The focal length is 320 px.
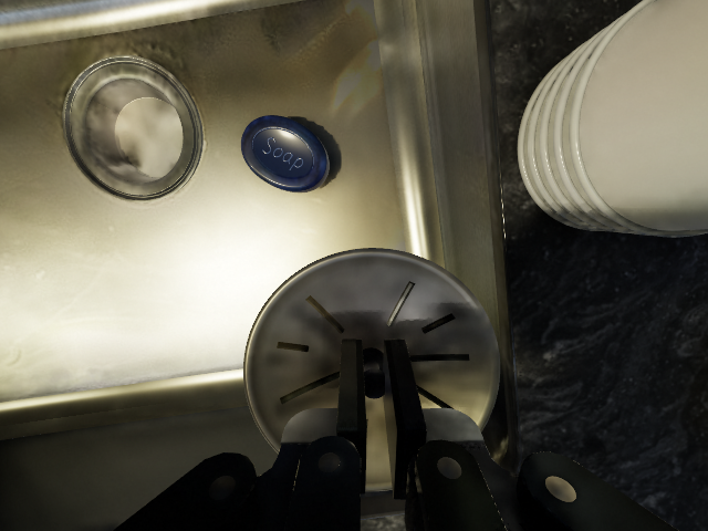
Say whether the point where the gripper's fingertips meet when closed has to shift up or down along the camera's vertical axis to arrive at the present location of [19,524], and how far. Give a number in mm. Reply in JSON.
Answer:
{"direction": "down", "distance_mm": 143}

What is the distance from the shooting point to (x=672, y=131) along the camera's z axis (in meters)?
0.084

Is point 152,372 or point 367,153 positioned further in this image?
point 152,372

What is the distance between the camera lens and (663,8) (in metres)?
0.092

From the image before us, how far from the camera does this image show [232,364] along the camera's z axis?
1.066 feet

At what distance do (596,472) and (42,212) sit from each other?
478 millimetres

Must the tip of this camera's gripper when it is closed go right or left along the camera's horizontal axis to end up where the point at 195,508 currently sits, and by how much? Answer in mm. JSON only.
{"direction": "left", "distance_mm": 31}

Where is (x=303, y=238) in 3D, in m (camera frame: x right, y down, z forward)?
(-0.048, -0.026, 0.304)

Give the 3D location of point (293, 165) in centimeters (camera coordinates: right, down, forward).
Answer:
(-5.1, -8.4, 26.7)

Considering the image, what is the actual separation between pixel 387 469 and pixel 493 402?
0.144 feet

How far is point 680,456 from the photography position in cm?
17.9

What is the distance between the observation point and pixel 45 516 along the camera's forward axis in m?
0.220

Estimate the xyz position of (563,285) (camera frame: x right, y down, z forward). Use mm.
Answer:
(106, 10, 161)

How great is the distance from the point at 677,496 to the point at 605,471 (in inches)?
1.86

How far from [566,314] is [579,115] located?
0.328 ft

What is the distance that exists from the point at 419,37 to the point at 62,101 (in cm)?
31.6

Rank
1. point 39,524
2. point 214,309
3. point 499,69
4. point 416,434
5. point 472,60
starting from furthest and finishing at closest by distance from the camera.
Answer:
1. point 214,309
2. point 39,524
3. point 472,60
4. point 499,69
5. point 416,434

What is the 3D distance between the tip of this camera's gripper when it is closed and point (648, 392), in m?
0.171

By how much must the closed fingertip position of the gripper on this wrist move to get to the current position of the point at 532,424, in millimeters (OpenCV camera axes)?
(92, 55, 69)

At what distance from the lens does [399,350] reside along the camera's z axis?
0.093m

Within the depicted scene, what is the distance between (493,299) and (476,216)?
0.053m

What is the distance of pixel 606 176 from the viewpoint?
0.107 m

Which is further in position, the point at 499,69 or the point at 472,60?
the point at 472,60

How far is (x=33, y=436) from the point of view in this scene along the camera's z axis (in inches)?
12.33

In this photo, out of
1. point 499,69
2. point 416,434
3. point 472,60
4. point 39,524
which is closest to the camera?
point 416,434

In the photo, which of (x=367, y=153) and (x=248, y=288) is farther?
(x=248, y=288)

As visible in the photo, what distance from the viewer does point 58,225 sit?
30.2 centimetres
